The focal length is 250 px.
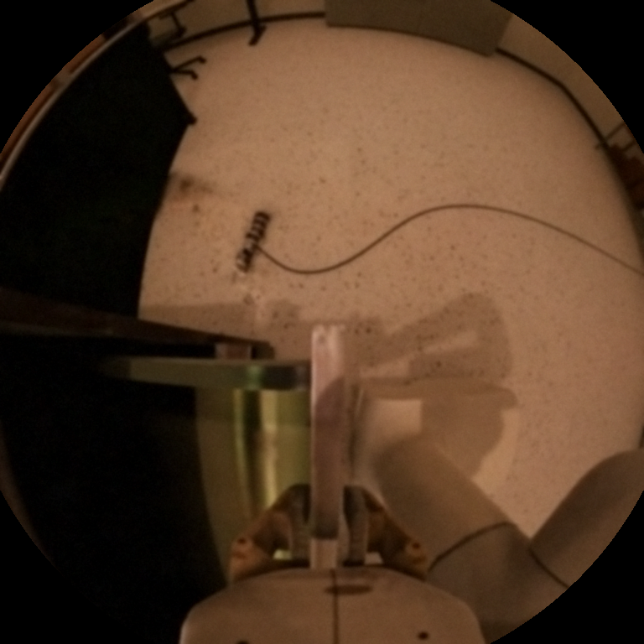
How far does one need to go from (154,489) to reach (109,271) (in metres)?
0.871

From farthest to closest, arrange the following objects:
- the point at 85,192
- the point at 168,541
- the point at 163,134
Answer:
the point at 163,134 > the point at 85,192 > the point at 168,541

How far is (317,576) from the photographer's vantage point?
0.050 m

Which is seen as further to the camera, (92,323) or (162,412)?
(162,412)

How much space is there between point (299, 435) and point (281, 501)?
0.417 ft

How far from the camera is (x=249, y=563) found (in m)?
0.063

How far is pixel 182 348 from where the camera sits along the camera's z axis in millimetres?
454

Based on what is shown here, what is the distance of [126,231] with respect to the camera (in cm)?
77.8

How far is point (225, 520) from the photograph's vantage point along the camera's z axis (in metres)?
0.234

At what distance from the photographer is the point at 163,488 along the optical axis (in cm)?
24.0

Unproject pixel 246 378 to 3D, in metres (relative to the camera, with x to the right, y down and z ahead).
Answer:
(-0.050, 0.037, 0.156)

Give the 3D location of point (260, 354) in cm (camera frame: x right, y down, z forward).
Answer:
(-15.8, 8.3, 62.4)

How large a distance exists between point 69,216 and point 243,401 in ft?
2.921

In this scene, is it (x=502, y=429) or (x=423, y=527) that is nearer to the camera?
(x=423, y=527)

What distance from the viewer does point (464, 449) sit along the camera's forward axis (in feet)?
1.782

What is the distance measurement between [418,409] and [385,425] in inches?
3.63

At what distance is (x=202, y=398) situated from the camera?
25.3 cm
